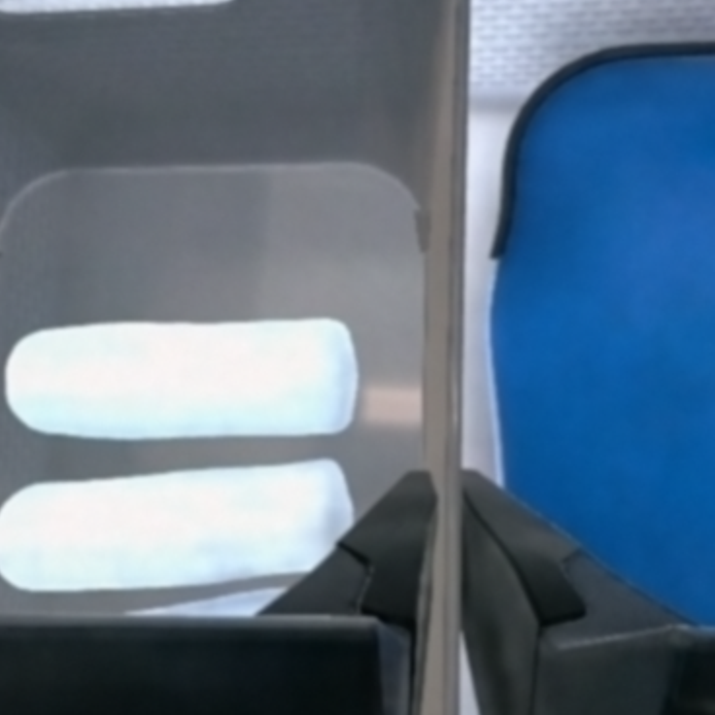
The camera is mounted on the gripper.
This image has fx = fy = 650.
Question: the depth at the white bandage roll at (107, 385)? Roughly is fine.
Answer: Around 0.15 metres.

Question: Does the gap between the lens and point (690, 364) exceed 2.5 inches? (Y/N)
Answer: Y.

